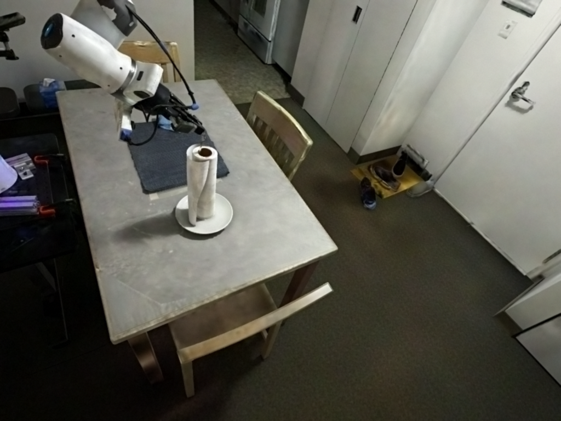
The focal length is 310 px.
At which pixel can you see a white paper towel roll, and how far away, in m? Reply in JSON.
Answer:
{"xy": [198, 166], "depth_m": 0.881}

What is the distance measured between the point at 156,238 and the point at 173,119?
0.450 metres

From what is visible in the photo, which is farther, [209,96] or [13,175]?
[209,96]

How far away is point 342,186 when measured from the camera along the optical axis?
2517mm

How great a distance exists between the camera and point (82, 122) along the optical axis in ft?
4.286

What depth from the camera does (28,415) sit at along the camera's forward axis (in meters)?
1.250

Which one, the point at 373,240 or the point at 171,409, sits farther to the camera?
the point at 373,240

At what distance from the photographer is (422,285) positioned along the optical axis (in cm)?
203.3

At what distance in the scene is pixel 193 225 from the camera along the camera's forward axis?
3.494 feet

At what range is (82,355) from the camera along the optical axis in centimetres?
141.9

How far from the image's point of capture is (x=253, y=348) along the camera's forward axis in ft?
5.190

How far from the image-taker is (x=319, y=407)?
1467 mm

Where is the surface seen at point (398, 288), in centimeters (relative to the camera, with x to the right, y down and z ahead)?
(75.1, 49.5, 198.5)

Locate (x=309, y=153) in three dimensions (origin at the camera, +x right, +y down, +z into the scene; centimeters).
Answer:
(25.1, -49.9, 271.2)

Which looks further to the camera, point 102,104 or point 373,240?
point 373,240

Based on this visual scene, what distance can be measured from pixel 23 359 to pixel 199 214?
1.109 m

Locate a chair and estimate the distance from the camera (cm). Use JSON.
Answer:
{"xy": [255, 310], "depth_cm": 124.3}

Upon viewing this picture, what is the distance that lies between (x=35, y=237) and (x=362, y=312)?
1601 millimetres

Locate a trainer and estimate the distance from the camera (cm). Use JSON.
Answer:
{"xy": [369, 200], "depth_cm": 237.4}

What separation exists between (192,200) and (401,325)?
147.3cm

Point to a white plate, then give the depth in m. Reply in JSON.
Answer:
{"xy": [225, 217], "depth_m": 1.109}
